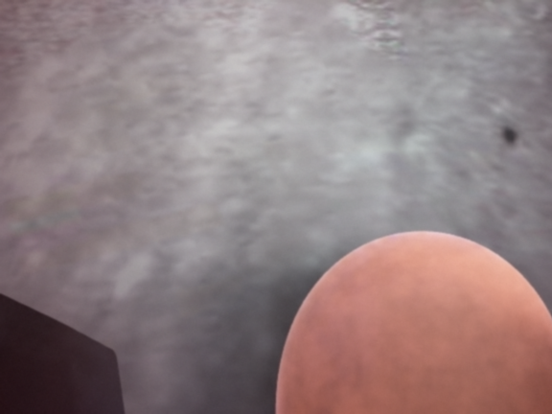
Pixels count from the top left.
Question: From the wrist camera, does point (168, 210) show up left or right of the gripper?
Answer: left

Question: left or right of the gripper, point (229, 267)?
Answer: left

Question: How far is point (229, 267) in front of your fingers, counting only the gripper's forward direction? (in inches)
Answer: 2.0 inches

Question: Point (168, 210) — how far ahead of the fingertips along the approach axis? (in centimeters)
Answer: 6.2 centimeters

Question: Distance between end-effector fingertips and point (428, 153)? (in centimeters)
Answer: 7.7 centimeters

